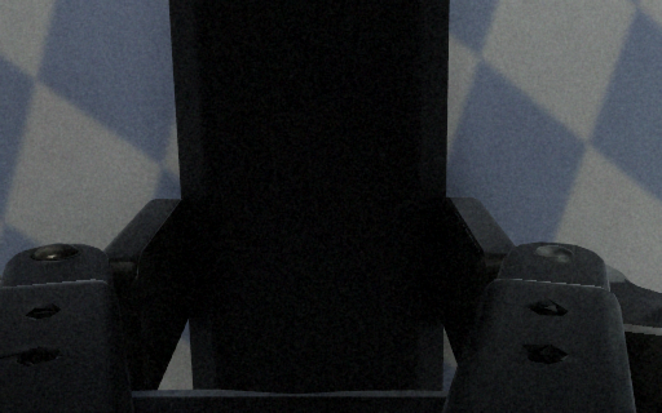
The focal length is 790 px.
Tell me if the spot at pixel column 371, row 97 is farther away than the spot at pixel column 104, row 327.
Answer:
yes
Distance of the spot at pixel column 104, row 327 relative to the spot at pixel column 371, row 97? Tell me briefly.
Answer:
They're about 7.0 cm apart.
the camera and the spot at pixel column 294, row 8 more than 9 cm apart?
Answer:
yes
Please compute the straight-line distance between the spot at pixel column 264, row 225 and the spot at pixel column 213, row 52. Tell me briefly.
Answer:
~2.8 cm
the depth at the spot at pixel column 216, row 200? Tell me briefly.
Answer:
12.5 cm or so.
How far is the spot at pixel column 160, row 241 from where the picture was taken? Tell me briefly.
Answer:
I'd estimate 11.5 cm.
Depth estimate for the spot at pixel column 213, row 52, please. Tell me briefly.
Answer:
About 11.9 cm.
